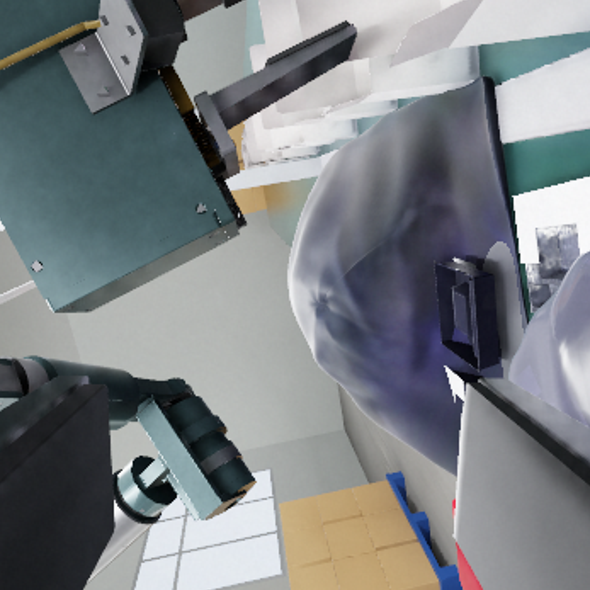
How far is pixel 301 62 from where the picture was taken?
221 millimetres

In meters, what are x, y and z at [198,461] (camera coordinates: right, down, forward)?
(-0.087, 0.150, 0.446)

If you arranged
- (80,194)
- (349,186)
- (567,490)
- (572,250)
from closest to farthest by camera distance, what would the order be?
(567,490) < (80,194) < (572,250) < (349,186)

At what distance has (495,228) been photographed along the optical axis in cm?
42.8

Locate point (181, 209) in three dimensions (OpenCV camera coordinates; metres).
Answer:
(-0.046, -0.034, 0.206)

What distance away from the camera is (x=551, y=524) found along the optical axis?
47 millimetres

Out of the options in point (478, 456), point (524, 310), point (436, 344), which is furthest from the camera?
point (436, 344)

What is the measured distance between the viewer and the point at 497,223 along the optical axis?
0.423 m

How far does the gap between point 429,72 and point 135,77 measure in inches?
11.47

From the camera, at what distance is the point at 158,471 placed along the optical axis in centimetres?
47.7

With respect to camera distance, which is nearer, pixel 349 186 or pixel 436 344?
pixel 436 344

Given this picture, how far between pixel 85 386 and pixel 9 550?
0.086 feet

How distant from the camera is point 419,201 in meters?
0.523

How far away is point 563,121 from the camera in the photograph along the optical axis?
1.047 ft

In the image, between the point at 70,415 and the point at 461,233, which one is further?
the point at 461,233

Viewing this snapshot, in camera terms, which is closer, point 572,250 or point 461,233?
point 572,250

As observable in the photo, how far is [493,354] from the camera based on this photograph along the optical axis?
0.439 m

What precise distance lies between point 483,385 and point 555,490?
2.3 centimetres

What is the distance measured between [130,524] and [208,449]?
11.2cm

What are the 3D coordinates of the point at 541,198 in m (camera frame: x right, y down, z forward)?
(0.157, -0.061, 0.324)

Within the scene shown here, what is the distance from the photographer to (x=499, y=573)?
0.058 m

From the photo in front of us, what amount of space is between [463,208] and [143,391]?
33.5cm

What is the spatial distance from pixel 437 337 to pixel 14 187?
430 millimetres
